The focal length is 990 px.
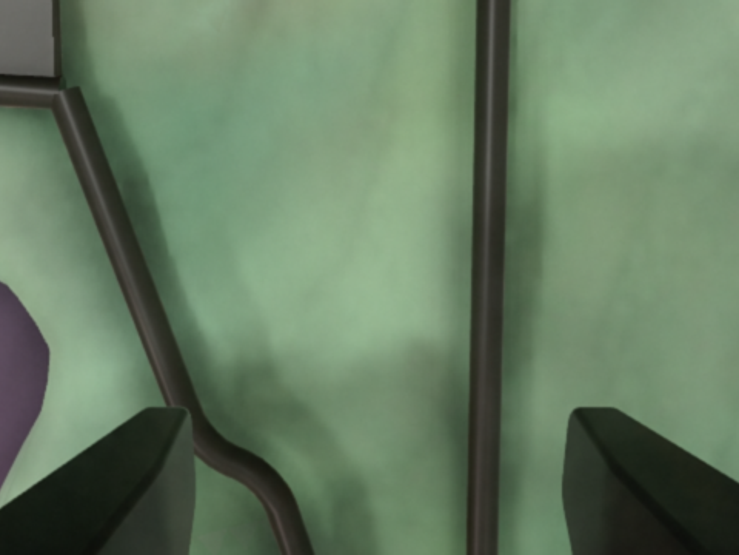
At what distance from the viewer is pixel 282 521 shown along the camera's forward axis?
0.604 ft

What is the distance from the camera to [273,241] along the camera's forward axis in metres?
0.19

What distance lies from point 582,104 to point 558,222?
0.073 feet

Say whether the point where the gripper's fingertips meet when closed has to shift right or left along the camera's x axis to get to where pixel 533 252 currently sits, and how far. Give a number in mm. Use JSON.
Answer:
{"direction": "right", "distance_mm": 30}

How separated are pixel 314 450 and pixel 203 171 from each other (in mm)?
58

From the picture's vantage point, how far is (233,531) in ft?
0.65

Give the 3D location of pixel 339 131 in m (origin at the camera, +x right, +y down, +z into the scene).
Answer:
(-0.006, -0.027, 0.188)

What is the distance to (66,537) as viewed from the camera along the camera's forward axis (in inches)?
2.58

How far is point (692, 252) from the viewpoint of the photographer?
188 mm

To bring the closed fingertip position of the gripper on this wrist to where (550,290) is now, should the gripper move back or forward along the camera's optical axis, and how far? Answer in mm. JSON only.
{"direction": "forward", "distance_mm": 95}

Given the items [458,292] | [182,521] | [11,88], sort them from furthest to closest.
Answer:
[458,292] → [11,88] → [182,521]

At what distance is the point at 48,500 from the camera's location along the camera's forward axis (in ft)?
0.23

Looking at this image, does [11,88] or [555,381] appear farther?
[555,381]

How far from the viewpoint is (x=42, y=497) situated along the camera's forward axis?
0.07 metres

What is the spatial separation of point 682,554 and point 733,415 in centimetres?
13.6

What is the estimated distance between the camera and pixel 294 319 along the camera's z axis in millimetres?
192

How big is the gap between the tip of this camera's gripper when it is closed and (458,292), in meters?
0.10

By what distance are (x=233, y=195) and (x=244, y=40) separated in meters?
0.03

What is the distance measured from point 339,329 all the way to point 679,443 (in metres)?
0.07

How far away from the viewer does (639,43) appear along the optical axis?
18.5 centimetres

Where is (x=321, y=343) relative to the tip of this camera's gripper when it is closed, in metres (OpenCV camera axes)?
(-0.010, -0.005, 0.096)

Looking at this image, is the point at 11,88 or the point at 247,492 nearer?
the point at 11,88

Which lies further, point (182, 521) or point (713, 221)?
point (713, 221)

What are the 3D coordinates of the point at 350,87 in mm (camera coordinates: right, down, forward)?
(-4, -36, 187)

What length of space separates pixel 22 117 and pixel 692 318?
0.13 metres

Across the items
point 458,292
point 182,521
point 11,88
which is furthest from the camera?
point 458,292

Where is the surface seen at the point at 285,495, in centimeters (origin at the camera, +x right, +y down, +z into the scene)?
(-1.6, 4.0, 18.4)
